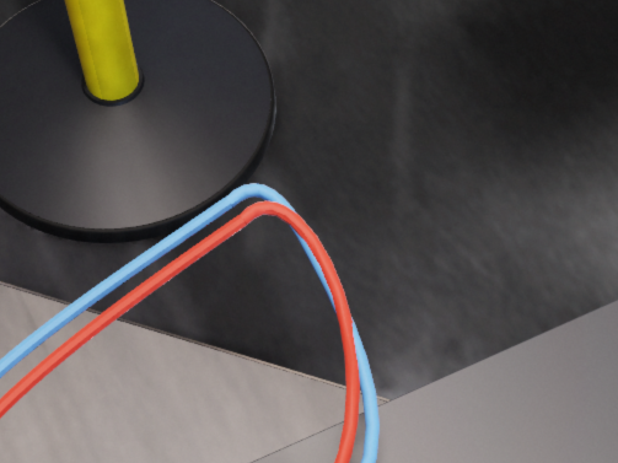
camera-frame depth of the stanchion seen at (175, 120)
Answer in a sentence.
The depth of the stanchion seen at (175, 120) is 1.68 meters.
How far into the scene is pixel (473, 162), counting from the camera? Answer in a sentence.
Pixel (473, 162) has a depth from the camera of 1.70 meters.
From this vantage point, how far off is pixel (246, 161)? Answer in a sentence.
The distance from the camera to pixel (246, 161) comes out to 1.68 meters.
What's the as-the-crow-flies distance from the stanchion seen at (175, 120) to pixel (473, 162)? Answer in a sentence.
Going straight from the stanchion seen at (175, 120) to pixel (473, 162) covers 0.36 meters.
